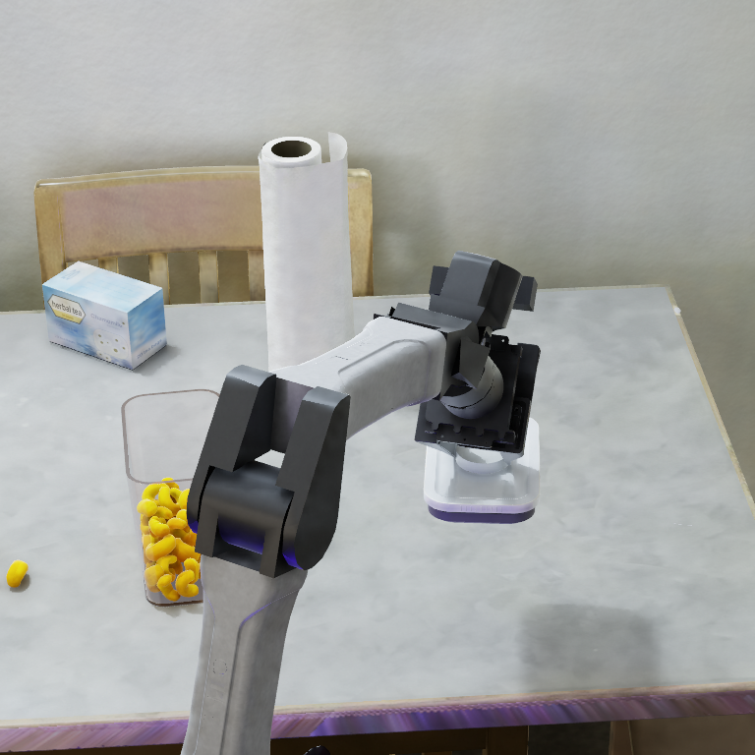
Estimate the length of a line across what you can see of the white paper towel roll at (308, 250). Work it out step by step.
True size ≈ 9.7 cm
Edges: (263, 253), (349, 249)
Size in pixels = √((349 - 263)² + (253 - 249)²) = 86 px
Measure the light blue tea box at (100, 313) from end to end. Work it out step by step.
True size ≈ 15.1 cm
Edges: (43, 295), (165, 335)
Size in pixels = √((165 - 43)² + (335 - 295)²) = 128 px
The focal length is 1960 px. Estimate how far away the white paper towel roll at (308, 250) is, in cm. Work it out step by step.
Depth = focal length × true size / size in pixels = 1960 × 9.7 / 86 = 221.1 cm
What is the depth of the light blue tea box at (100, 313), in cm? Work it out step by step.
Depth = focal length × true size / size in pixels = 1960 × 15.1 / 128 = 231.2 cm
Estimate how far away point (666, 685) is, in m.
1.81
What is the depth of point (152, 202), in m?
2.42
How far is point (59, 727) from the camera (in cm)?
177.6
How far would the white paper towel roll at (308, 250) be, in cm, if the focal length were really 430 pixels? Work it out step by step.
Depth = focal length × true size / size in pixels = 430 × 9.7 / 86 = 48.5 cm
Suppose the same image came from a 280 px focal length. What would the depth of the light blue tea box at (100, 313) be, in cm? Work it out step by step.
Depth = focal length × true size / size in pixels = 280 × 15.1 / 128 = 33.0 cm
